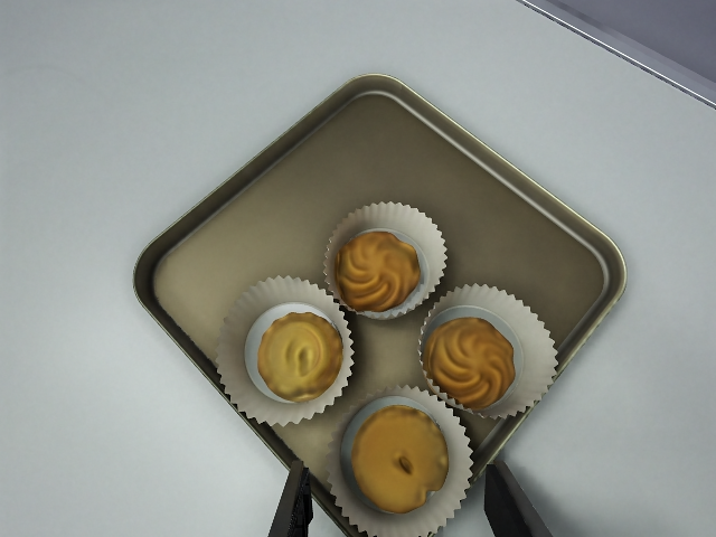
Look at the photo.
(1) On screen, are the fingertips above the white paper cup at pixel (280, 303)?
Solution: no
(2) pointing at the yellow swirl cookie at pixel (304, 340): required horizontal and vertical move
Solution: left 39 mm and up 41 mm
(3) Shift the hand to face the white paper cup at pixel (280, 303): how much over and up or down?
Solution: left 54 mm and up 53 mm
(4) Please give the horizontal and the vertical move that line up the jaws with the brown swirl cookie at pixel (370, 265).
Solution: left 9 mm and up 73 mm
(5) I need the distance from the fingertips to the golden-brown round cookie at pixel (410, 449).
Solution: approx. 29 mm
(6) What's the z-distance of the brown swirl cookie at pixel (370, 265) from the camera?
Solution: approx. 202 mm
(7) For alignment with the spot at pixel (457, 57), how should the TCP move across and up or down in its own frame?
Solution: right 49 mm and up 195 mm
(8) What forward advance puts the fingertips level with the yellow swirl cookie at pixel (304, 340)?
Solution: approx. 44 mm
